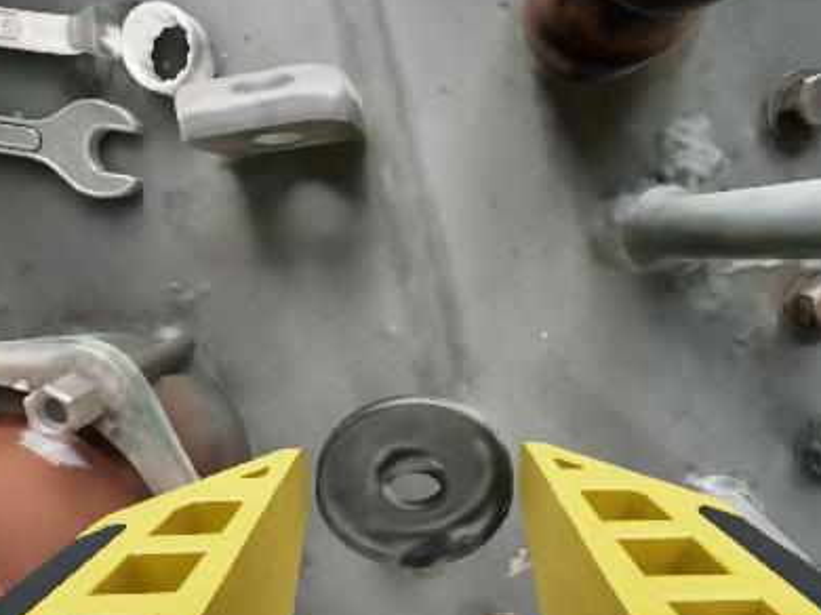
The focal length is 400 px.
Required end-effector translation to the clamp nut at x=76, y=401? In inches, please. left: 3.5 in, then up: 0.1 in, then forward: 0.7 in
